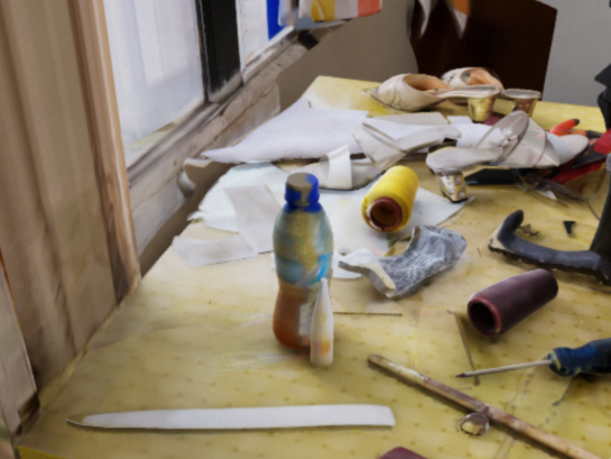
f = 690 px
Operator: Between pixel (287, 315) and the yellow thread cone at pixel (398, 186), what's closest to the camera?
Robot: I'd say pixel (287, 315).
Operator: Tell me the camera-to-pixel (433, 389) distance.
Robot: That's 68.6 cm.
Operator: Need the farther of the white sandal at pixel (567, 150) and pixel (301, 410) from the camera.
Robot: My answer is the white sandal at pixel (567, 150).
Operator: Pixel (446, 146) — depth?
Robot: I'd say 107.5 cm.
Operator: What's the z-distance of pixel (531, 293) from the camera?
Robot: I'd estimate 77.1 cm.
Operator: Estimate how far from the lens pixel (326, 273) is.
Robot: Somewhere near 70.0 cm.
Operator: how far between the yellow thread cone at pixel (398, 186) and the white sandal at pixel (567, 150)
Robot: Just about 29.3 cm.
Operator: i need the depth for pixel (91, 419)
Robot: Maybe 65.5 cm.
